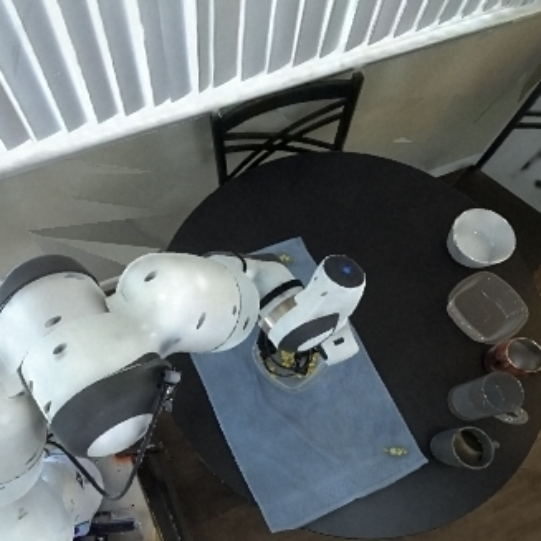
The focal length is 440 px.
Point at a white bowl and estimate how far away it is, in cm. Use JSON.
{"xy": [473, 225], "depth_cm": 121.0}
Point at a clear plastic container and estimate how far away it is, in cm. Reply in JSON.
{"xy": [478, 296], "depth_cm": 116.9}
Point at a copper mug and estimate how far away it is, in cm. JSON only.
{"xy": [523, 361], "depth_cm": 108.6}
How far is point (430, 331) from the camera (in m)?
1.14
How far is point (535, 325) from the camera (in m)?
1.15
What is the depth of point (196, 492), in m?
1.72
